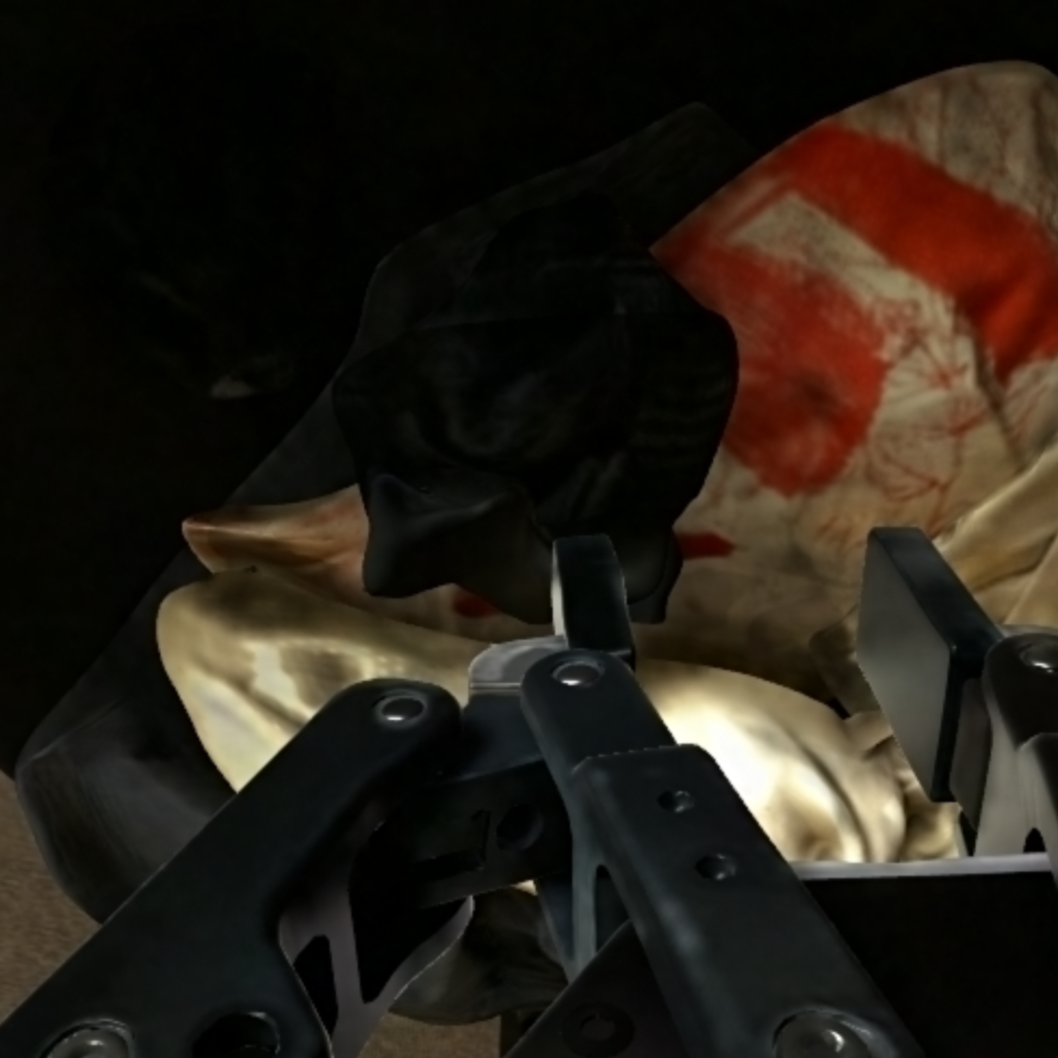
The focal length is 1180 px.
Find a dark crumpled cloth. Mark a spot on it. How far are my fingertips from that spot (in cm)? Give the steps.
Where the fingertips would meet: at (728, 593), depth ≈ 17.1 cm
Dark crumpled cloth: at (508, 371), depth ≈ 23.3 cm
Ahead = object depth - fingertip depth = 23.3 - 17.1 = 6.2 cm
Right of the fingertips ≈ -3.4 cm
Down from the fingertips ≈ -4.5 cm
Straight-line distance = sqrt(ahead^2 + right^2 + down^2) = sqrt(6.2^2 + (-3.4)^2 + (-4.5)^2) = 8.4 cm
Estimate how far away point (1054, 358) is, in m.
0.265
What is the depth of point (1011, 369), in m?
0.264
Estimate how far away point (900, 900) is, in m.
0.094
